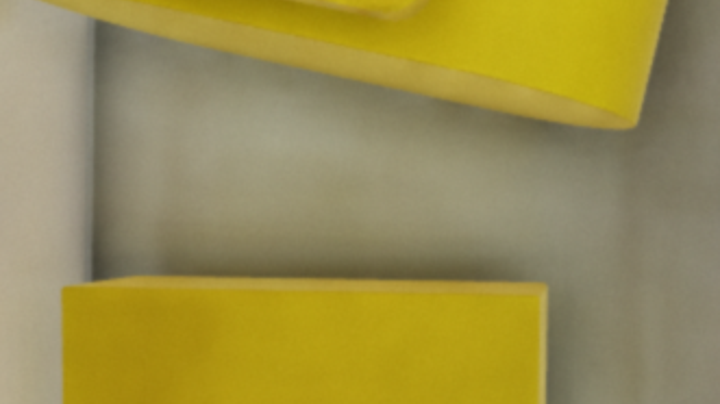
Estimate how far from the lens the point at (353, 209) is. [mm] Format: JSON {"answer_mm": 136}
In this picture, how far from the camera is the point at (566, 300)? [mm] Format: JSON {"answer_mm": 131}
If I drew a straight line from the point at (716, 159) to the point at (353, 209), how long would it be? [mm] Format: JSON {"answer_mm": 42}
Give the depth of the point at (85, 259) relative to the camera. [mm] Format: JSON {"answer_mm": 143}
